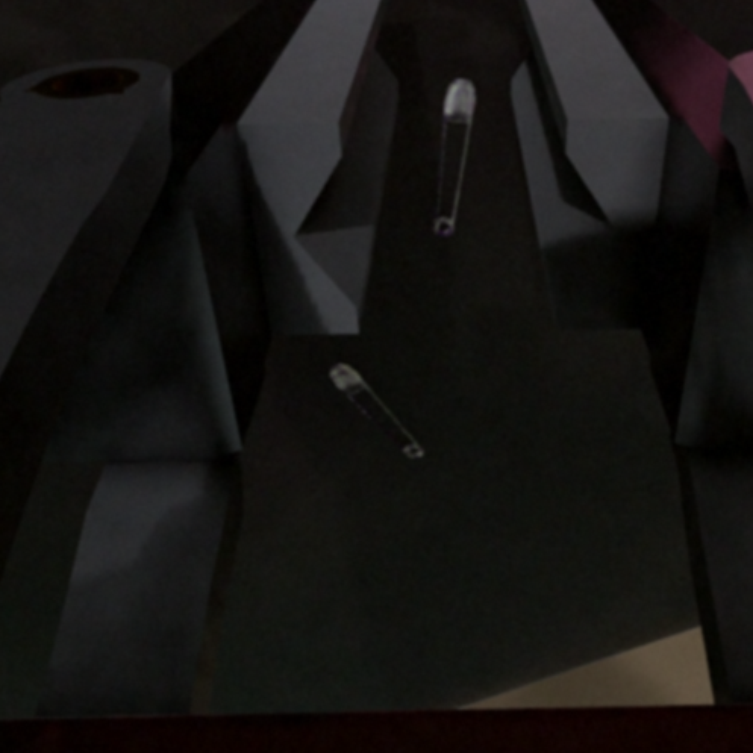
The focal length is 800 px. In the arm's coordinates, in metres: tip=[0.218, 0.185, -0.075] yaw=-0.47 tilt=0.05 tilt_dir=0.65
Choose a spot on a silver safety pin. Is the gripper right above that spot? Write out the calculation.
Silver safety pin: at (455, 99)
Spot straight below the gripper: (451, 11)
Gap right in the picture ≈ -0.001 m
Gap up in the picture ≈ -0.014 m
Picture right, in the arm's axes = (cos(yaw), sin(yaw)) = (cos(-0.47), sin(-0.47)) = (0.892, -0.453)
Picture up, in the arm's axes = (-sin(yaw), cos(yaw)) = (0.453, 0.892)
Move = gap right * picture right + gap up * picture up = -0.001 * (0.892, -0.453) + (-0.014) * (0.453, 0.892) = (-0.007, -0.012) m
New position = tip + move = (0.218, 0.185) + (-0.007, -0.012) = (0.211, 0.173) m
Length of the move = sqrt((-0.007)^2 + (-0.012)^2) = 0.014 m
Lined up (within 0.02 m)? 0.014 < 0.02, so yes
